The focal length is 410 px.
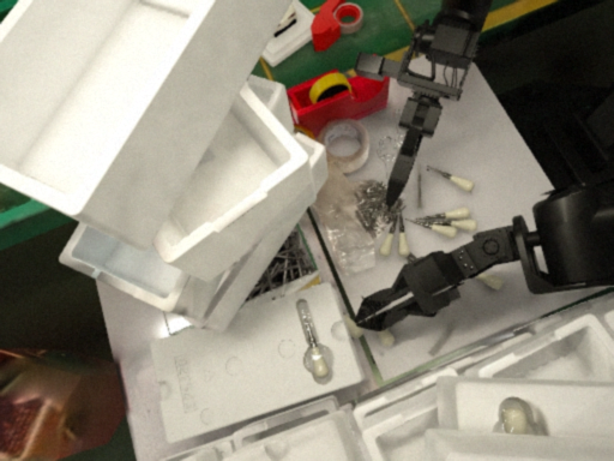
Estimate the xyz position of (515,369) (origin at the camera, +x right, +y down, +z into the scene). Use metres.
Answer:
(0.304, 0.202, 0.601)

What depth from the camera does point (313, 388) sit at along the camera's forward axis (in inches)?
25.37

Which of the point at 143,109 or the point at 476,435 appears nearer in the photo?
the point at 143,109

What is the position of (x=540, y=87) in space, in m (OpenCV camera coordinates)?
(0.752, -0.462, 1.328)

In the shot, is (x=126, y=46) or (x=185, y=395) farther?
(x=185, y=395)

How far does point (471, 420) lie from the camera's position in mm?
415

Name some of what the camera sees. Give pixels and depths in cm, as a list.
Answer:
- small red handheld tape dispenser [325, 25]: 92.9 cm
- white foam insert [241, 385]: 66.2 cm
- clear tape roll [348, 161]: 81.3 cm

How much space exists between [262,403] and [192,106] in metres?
0.48

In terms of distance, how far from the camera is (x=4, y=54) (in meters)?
0.35

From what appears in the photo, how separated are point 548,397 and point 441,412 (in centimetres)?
12.3

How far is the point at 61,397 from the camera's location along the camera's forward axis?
114.2cm

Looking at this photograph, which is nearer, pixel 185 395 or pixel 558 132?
pixel 185 395

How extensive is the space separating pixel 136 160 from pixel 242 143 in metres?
0.20

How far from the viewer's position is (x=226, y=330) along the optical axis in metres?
0.69

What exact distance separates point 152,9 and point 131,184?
0.792 ft

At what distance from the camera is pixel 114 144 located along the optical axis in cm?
30.1

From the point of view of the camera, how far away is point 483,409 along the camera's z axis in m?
0.42

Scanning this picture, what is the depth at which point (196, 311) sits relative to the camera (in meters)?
0.54
